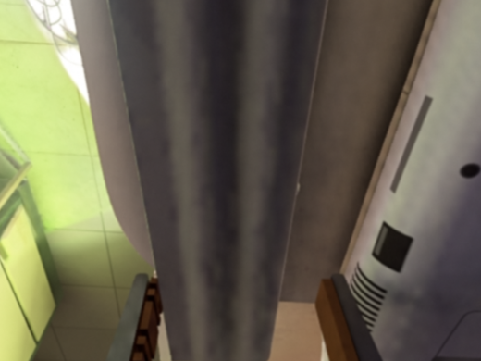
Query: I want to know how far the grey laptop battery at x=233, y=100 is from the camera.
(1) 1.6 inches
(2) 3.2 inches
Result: (2) 3.2 inches
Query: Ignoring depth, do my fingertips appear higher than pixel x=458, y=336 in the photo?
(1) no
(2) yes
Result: (2) yes
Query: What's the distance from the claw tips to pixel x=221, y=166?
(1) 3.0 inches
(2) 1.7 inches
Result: (2) 1.7 inches
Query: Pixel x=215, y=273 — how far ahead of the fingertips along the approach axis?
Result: 0.5 inches
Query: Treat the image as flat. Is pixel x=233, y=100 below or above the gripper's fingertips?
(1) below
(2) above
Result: (2) above
